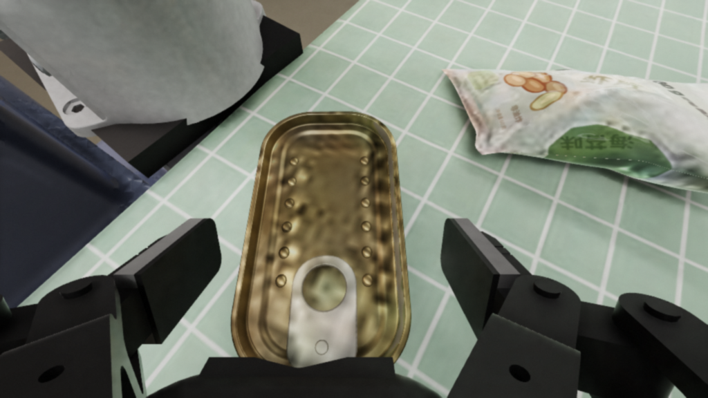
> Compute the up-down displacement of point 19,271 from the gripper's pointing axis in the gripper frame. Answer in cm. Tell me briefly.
Offset is 11.6 cm down.
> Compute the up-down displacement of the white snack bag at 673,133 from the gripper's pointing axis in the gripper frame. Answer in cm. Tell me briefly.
Offset is 3.2 cm up.
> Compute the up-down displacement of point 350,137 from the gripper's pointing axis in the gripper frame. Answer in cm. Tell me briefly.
Offset is 3.5 cm up.
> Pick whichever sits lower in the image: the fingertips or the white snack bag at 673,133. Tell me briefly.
The fingertips are lower in the image.
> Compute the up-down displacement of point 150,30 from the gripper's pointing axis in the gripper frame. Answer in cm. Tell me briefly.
Offset is 8.7 cm up.
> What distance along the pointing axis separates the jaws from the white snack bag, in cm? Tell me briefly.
Roughly 6.1 cm.
